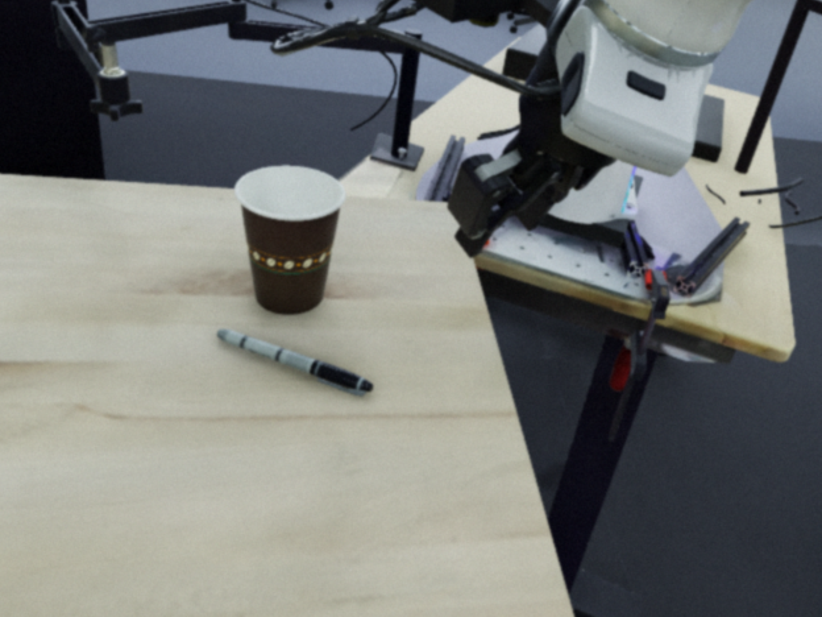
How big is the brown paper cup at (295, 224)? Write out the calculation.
True size ≈ 12.7 cm
Opposite edges: (284, 166), (313, 308)
Size in the image = √((313 − 284)² + (308 − 166)²) = 145 px
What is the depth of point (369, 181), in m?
1.067
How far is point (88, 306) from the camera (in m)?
0.576
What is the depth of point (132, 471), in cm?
45.4
